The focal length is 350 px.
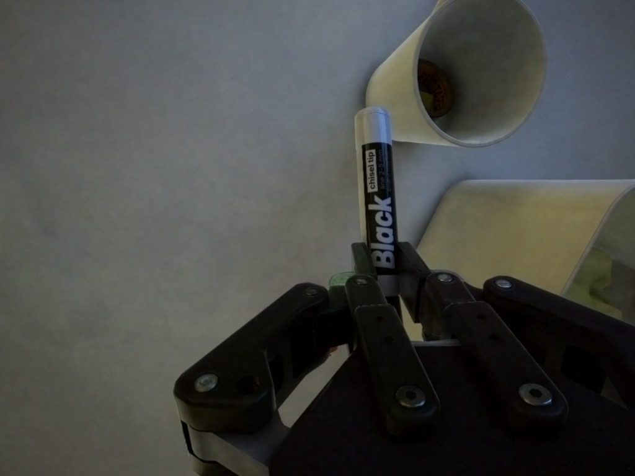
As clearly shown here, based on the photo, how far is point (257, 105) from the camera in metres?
0.279

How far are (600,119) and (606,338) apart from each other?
33.9 cm

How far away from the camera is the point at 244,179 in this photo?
289 millimetres

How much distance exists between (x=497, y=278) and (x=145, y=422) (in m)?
0.333

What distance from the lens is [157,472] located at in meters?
0.335

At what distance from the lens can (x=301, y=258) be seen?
313 millimetres

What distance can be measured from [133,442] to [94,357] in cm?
9.1

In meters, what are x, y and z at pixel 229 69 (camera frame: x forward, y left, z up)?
(0.269, 0.067, 0.128)

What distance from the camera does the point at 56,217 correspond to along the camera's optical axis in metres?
0.271

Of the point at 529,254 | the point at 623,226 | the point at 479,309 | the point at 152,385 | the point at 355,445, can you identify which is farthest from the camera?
the point at 152,385

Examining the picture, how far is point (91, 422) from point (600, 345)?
0.376 meters

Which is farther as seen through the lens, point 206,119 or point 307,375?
point 307,375

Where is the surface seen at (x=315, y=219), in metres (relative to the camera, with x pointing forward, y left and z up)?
(0.308, 0.001, 0.016)

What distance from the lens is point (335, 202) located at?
12.12 inches

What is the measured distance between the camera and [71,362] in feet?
0.976

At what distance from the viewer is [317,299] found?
0.116 m

